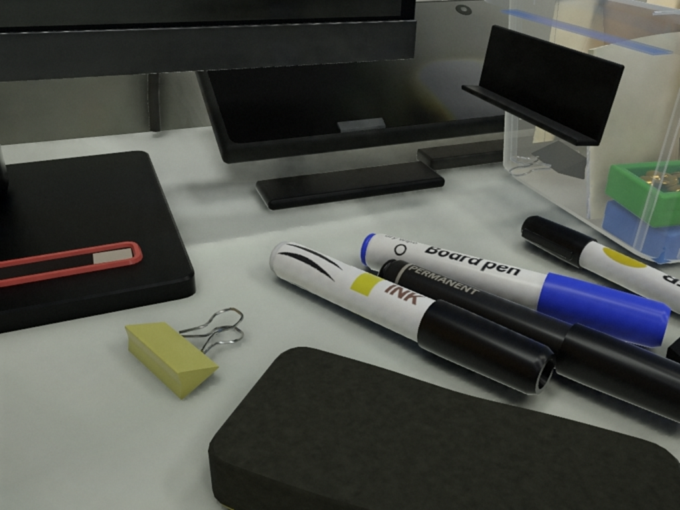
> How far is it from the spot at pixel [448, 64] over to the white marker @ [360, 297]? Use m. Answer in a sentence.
The actual distance between the spot at pixel [448, 64] and the white marker @ [360, 297] is close to 0.243 m.
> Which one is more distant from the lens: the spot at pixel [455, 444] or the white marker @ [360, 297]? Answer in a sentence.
Of the spot at pixel [455, 444] and the white marker @ [360, 297], the one farther from the camera is the white marker @ [360, 297].
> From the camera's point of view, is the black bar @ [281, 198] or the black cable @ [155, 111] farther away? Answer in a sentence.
Comparing how far the black cable @ [155, 111] and the black bar @ [281, 198] are from the camera, the farther is the black cable.
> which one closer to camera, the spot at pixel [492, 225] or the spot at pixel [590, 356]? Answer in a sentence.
From the camera's viewpoint, the closer of the spot at pixel [492, 225] and the spot at pixel [590, 356] is the spot at pixel [590, 356].
